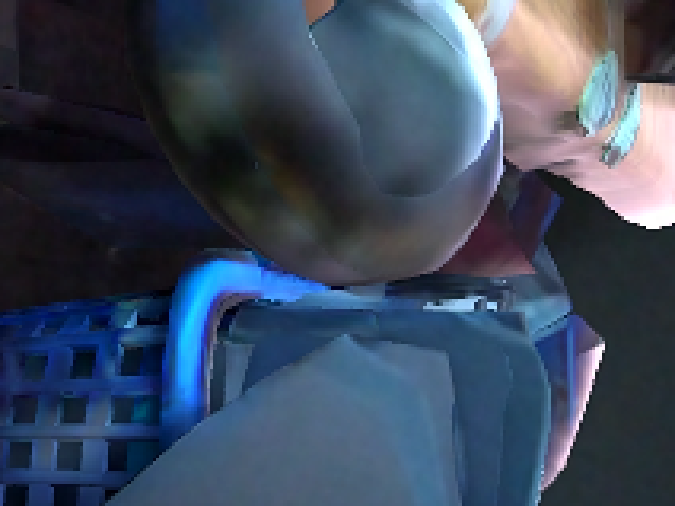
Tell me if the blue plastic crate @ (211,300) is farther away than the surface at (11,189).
No
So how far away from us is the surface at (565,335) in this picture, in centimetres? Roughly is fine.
Close to 160 cm.
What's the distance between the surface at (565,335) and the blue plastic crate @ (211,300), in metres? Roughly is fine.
Estimated: 1.20 m.
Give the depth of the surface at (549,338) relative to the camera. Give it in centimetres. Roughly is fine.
I'd estimate 158 cm.
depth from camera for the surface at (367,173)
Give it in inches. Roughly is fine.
That's 4 in.
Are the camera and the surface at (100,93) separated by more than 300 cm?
No
